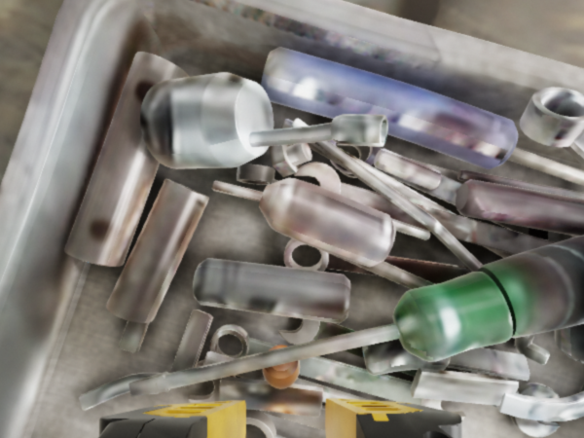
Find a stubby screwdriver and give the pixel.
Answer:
(310, 224)

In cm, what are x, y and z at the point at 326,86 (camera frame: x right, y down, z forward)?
(1.3, -5.2, 14.6)

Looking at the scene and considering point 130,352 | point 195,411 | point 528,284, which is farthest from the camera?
point 130,352

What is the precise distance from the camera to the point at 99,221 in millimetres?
151

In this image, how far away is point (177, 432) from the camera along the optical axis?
0.077m

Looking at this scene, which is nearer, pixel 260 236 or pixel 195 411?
pixel 195 411

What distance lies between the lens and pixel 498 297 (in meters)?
0.133

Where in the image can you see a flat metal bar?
(439, 390)

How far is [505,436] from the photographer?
0.174 m

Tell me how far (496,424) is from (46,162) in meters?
0.222

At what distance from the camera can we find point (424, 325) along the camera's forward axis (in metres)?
0.133

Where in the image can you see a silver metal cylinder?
(214, 127)

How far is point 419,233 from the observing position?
158 mm

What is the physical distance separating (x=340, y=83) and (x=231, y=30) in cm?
5.1

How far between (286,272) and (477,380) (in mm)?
92

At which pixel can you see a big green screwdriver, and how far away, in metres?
[498, 291], 0.134 metres

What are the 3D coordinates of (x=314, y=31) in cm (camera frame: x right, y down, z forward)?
(0.9, -7.1, 14.1)

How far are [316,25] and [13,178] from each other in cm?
12.5

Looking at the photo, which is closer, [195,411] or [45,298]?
[195,411]

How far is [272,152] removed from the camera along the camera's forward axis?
15.4 cm

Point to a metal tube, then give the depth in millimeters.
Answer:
[127, 173], 153 millimeters

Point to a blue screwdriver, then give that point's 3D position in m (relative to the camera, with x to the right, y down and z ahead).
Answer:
[469, 133], at (0.070, -0.034, 0.148)

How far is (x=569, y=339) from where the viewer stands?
15.5cm
